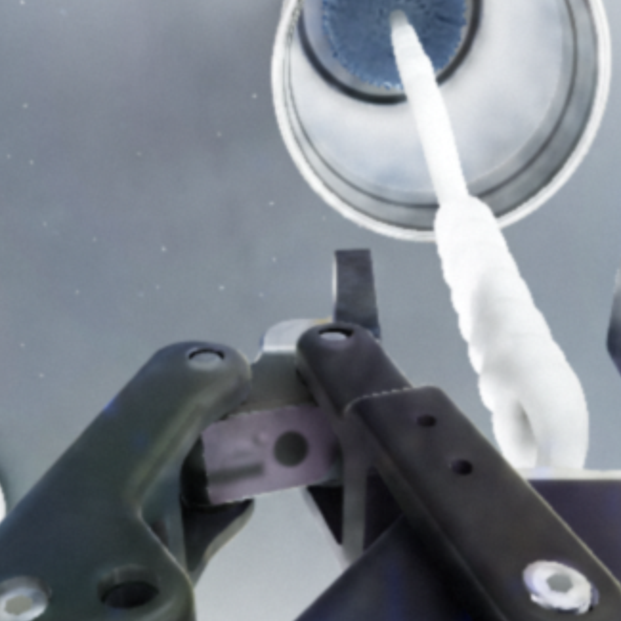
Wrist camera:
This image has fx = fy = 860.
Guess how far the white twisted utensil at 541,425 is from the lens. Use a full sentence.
From the lens, the white twisted utensil at 541,425 is about 127 mm away.
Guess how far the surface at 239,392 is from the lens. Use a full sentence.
From the lens, the surface at 239,392 is about 116 mm away.
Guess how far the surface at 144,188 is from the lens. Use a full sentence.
From the lens, the surface at 144,188 is about 463 mm away.
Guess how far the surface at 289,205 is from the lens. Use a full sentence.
From the lens, the surface at 289,205 is about 465 mm away.
